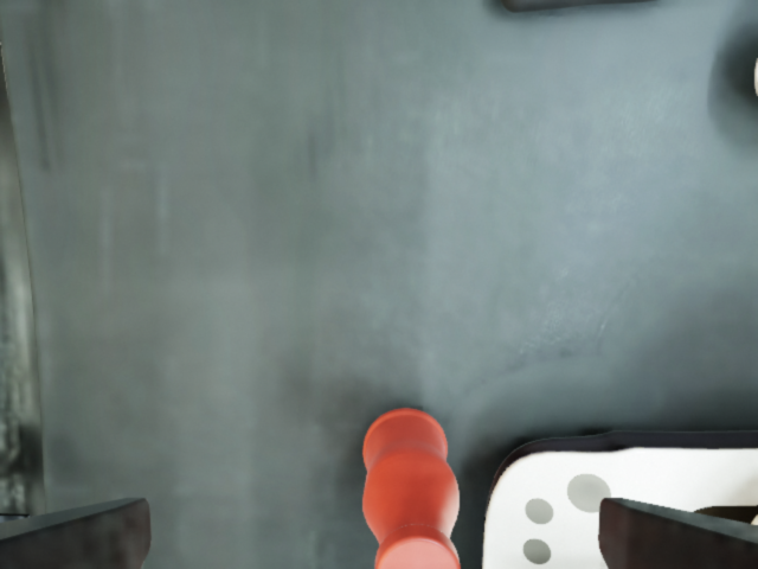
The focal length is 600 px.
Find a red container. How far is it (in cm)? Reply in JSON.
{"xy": [408, 459], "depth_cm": 17.5}
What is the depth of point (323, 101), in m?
0.198
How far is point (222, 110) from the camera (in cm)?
19.9
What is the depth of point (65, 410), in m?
0.214
